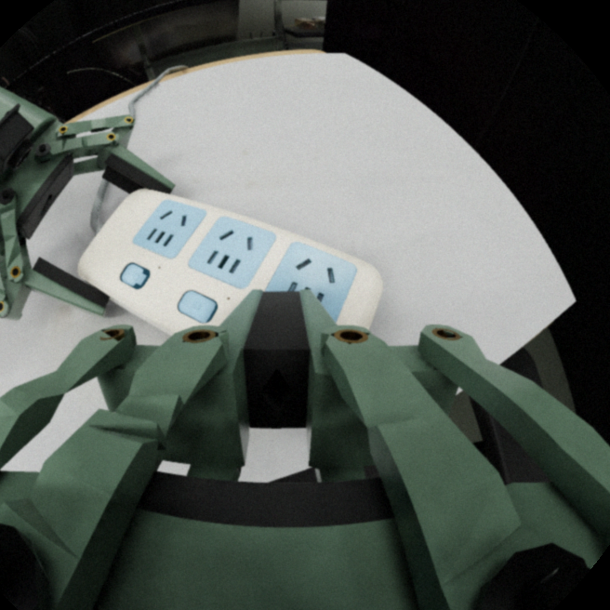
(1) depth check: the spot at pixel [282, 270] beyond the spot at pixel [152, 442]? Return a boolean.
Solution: true
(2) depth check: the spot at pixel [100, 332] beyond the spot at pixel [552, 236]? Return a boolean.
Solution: false
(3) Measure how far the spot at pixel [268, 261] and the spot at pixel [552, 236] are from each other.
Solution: 128.6 cm
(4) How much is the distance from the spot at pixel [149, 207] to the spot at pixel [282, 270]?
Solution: 9.2 cm
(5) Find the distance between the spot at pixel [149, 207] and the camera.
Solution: 13.5 cm
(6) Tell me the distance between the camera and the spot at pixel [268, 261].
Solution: 12.4 cm
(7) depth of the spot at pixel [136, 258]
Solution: 12.2 cm
